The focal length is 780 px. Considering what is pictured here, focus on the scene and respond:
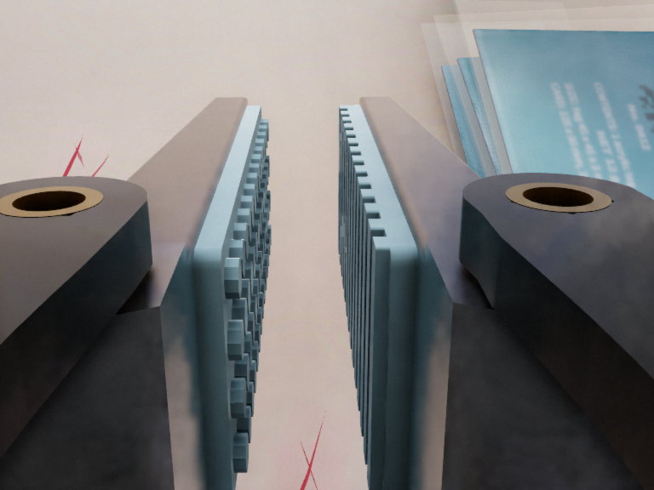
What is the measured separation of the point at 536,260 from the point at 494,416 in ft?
0.040

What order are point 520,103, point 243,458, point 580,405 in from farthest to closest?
1. point 520,103
2. point 243,458
3. point 580,405

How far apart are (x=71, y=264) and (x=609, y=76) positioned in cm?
16.9

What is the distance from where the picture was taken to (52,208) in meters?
0.047

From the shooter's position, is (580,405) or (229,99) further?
(229,99)

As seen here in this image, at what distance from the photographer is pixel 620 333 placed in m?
0.029

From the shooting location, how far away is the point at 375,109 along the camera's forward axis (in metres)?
0.102

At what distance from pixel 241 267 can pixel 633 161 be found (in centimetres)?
13.5

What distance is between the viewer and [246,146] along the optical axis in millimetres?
86

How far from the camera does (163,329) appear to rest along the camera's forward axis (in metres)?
0.043

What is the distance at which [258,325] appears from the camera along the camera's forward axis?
8.3 cm

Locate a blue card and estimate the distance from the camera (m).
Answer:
(466,82), 0.179 m

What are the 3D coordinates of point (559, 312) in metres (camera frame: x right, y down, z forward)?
(0.010, 0.003, 0.033)

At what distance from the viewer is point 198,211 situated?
0.200ft

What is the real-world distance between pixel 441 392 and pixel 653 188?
14.0 centimetres

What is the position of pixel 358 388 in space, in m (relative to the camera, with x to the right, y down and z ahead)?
(0.003, 0.014, 0.075)

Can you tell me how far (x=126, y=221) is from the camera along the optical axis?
0.135ft

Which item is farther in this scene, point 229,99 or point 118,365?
point 229,99
